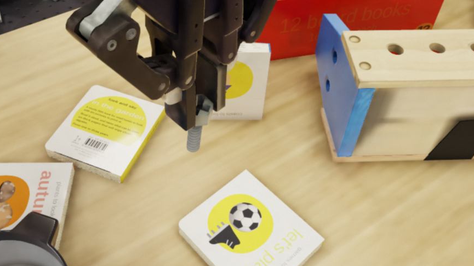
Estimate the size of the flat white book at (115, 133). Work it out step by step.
Actual span ≈ 9.2 cm
Endpoints: (67, 116), (145, 145)
Span in the image = √((145 − 67)² + (145 − 116)²) = 83 px
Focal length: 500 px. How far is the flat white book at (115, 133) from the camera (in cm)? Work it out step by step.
Depth = focal length × actual span ÷ span in the image = 500 × 9.2 ÷ 83 = 55.4 cm
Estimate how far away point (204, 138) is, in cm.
54.3
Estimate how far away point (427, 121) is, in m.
0.487
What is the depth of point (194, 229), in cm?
45.3
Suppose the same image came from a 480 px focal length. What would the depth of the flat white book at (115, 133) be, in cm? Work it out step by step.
Depth = focal length × actual span ÷ span in the image = 480 × 9.2 ÷ 83 = 53.2 cm
